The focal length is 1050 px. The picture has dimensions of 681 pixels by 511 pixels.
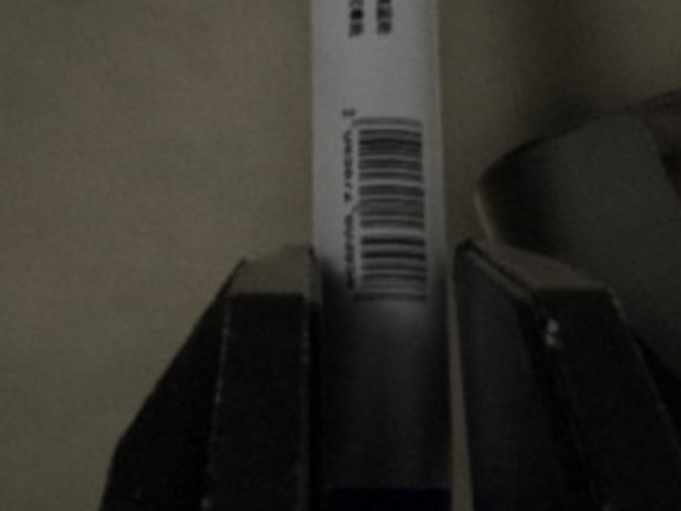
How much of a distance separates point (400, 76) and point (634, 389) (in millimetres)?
46

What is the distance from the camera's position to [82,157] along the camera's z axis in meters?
0.162

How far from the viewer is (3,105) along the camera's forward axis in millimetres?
163

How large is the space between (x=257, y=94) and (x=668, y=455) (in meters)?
0.110

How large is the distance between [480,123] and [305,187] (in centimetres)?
2.9

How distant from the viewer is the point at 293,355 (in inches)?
2.91

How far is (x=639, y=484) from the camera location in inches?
2.53

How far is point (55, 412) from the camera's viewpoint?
154 mm

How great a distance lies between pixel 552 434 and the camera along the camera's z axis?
69 mm

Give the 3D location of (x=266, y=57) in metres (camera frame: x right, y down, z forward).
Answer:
(-0.012, -0.031, 0.166)

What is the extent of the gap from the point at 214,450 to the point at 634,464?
2.6 cm

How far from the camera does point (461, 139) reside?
164 millimetres

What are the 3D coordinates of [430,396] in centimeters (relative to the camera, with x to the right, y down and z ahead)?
(0.8, 1.3, 10.1)

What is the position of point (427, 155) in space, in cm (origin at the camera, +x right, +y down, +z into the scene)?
(0.9, -1.0, 10.7)

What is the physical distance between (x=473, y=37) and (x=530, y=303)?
0.093m

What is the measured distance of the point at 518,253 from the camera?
0.101 meters

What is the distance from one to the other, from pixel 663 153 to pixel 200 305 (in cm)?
7.3

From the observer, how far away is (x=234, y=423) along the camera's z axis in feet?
0.222
